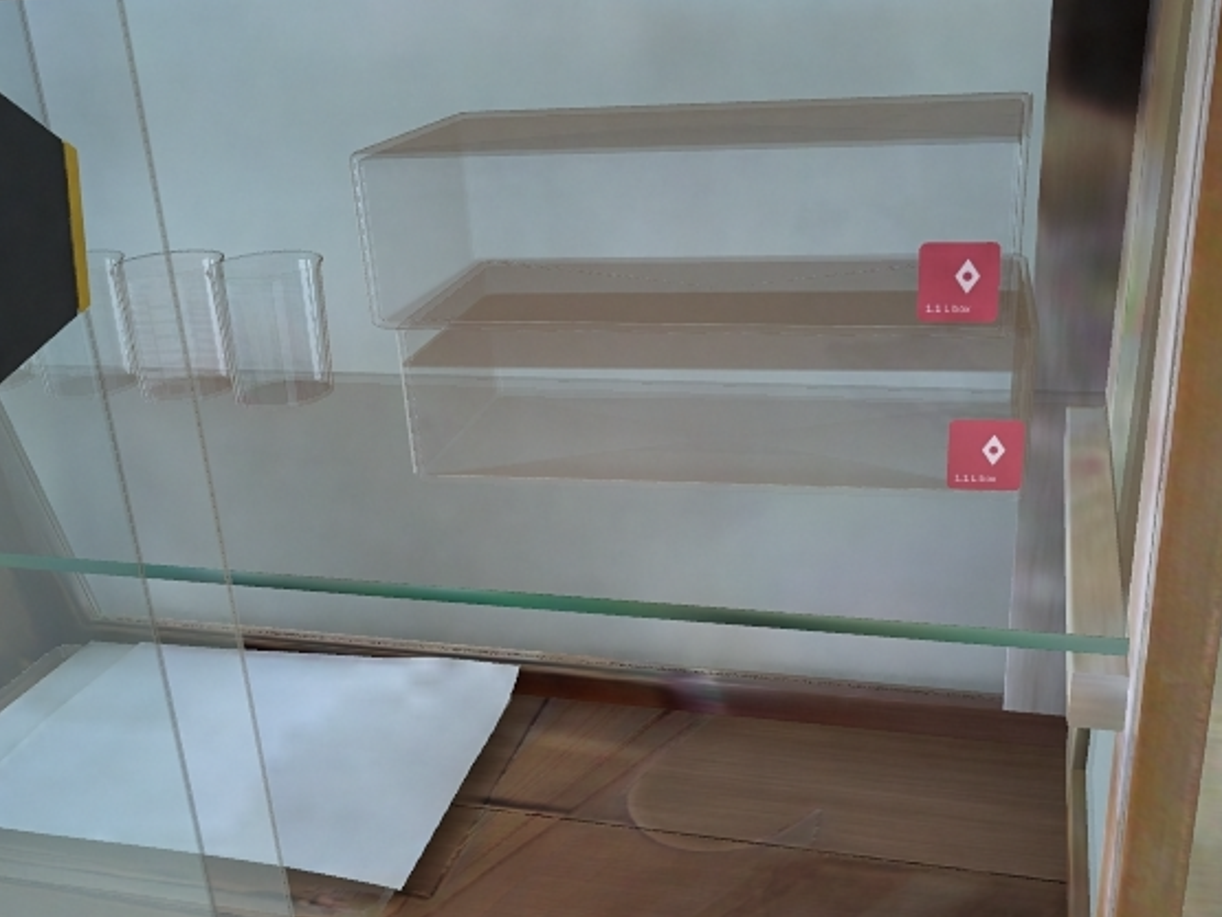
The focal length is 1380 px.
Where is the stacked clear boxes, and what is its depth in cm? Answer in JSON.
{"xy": [565, 436], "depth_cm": 44.1}
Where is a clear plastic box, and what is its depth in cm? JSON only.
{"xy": [612, 192], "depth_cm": 39.5}
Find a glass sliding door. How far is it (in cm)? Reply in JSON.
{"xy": [168, 542], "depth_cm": 37.9}
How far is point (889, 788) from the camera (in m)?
0.604
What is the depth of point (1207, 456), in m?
0.273
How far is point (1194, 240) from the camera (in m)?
0.259
